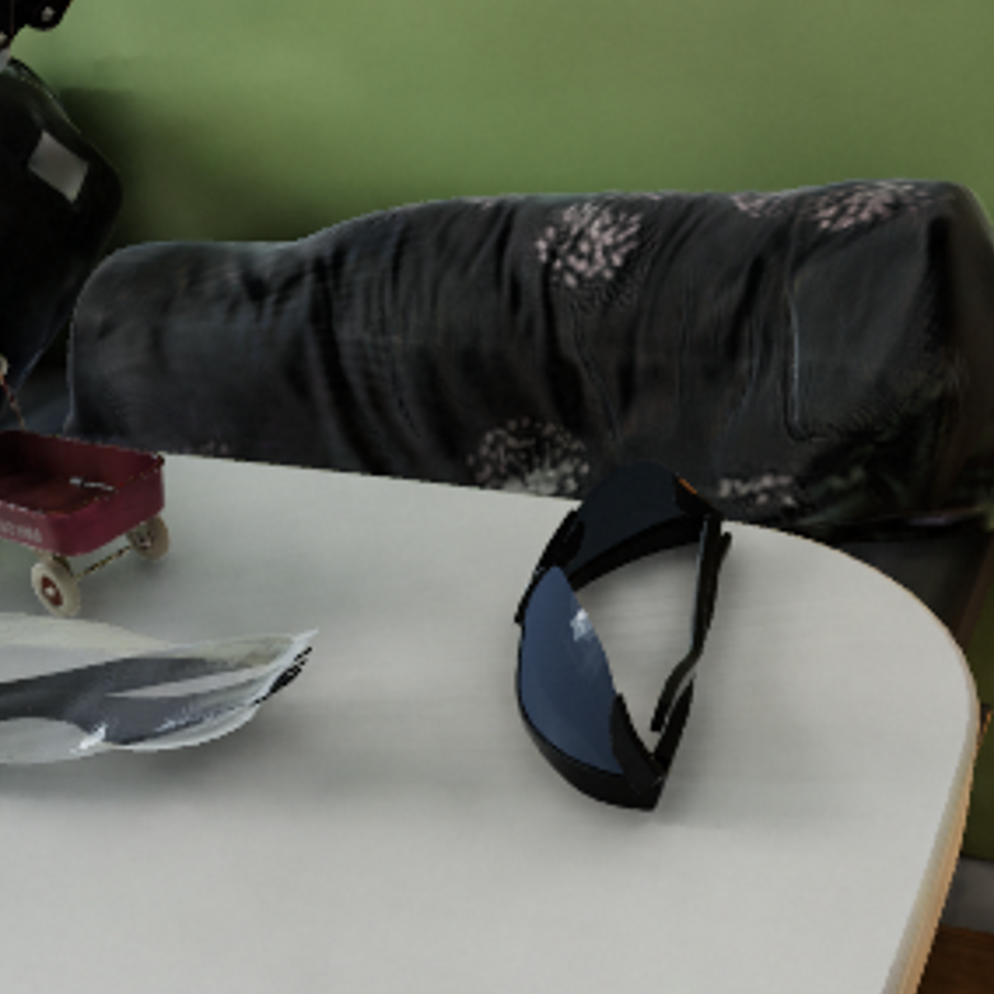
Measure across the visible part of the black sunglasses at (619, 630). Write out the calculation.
Physical span ≈ 5.0 cm
Edges: (518, 605), (702, 651)
Span in pixels = √((702 - 518)² + (651 - 605)²) = 190 px
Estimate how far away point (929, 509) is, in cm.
76.1
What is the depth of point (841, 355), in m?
0.70
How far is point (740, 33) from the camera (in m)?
0.82
